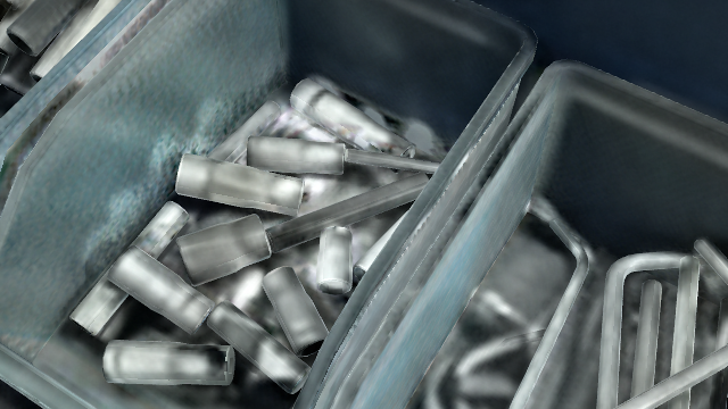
Where along the depth axis is point <192, 280>, counting from the camera? Report lengths in inches.
=> Approximately 12.7 inches.
is the silver metal cylinder at <241, 326> closer than 5.8 inches to the camera
True or false?
=> false
What depth does the camera see point <716, 284> at? Report lengths in inches.
=> About 13.1 inches.
distance from camera to the socket at <189, 361>? Report lengths in inches.
=> 12.0 inches.
